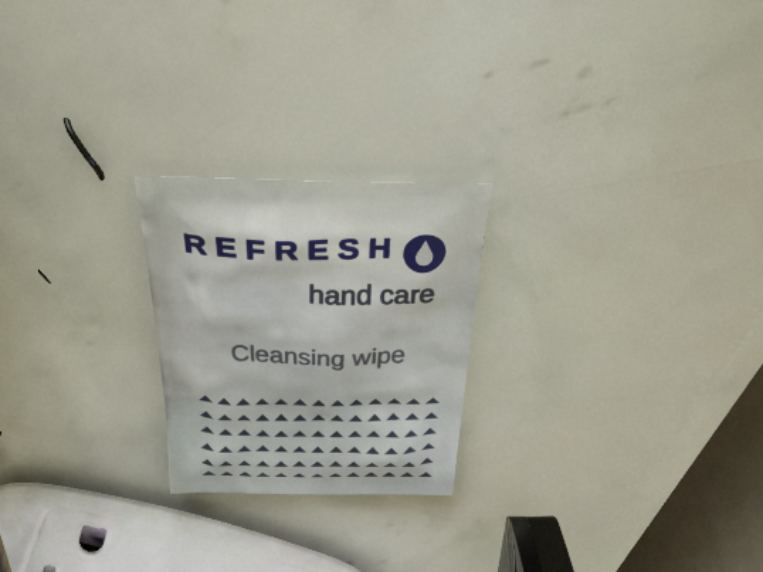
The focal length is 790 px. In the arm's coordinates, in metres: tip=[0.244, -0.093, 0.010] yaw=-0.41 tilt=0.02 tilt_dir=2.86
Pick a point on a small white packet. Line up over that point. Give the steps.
Small white packet: pixel (299, 356)
Spot straight below the gripper: (274, 363)
Offset right in the picture ≈ 0.006 m
Offset up in the picture ≈ 0.002 m
Picture right, in the arm's axes = (cos(yaw), sin(yaw)) = (cos(-0.41), sin(-0.41)) = (0.917, -0.399)
Picture up, in the arm's axes = (-sin(yaw), cos(yaw)) = (0.399, 0.917)
Move = offset right · picture right + offset up · picture up = 0.006 · (0.917, -0.399) + 0.002 · (0.399, 0.917) = (0.006, -0.001) m
Goal = tip + move = (0.244, -0.093) + (0.006, -0.001) = (0.250, -0.094) m
Distance to move = √(0.006² + (-0.001)²) = 0.006 m
Lined up already (within 0.02 m)? 0.006 < 0.02, so yes
